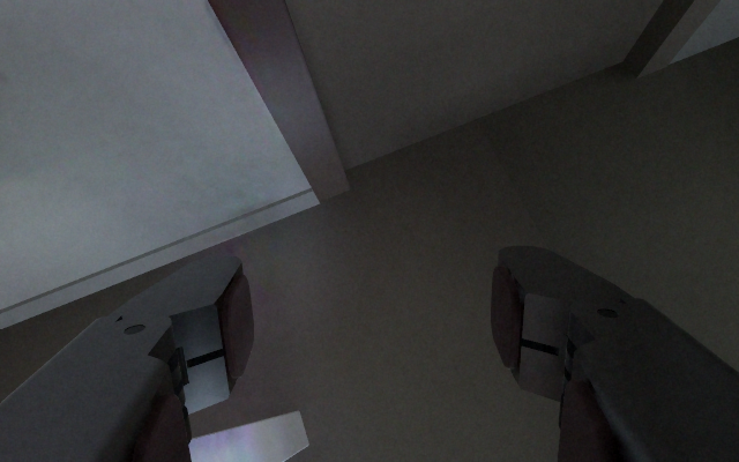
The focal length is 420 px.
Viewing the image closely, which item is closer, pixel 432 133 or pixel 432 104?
pixel 432 104

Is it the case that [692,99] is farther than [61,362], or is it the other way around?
[692,99]

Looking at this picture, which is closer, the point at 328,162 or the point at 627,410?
the point at 627,410

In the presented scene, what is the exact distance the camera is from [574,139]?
42.92 inches

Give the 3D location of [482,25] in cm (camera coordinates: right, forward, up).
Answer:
(22.1, 81.8, 40.2)

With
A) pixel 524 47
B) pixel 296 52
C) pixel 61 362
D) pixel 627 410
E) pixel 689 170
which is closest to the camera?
pixel 627 410

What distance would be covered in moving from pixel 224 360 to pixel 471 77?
0.962 metres

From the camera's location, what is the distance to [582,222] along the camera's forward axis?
3.335ft

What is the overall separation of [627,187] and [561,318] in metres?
1.093

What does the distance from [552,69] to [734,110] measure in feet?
1.588

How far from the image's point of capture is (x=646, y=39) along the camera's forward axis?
3.444 ft

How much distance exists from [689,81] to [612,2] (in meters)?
0.398

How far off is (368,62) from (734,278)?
36.97 inches

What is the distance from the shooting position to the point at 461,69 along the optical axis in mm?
920

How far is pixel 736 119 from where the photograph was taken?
106.2 cm

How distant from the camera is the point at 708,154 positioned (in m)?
1.040

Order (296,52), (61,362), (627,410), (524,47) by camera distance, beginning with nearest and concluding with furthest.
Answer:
1. (627,410)
2. (61,362)
3. (296,52)
4. (524,47)

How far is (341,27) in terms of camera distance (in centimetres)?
69.7

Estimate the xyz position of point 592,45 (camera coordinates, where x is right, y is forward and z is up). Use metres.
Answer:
(0.549, 1.025, 0.455)

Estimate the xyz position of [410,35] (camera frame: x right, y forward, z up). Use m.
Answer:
(0.076, 0.771, 0.361)

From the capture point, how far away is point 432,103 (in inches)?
39.18

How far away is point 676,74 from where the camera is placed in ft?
3.677

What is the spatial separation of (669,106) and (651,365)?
1.292m
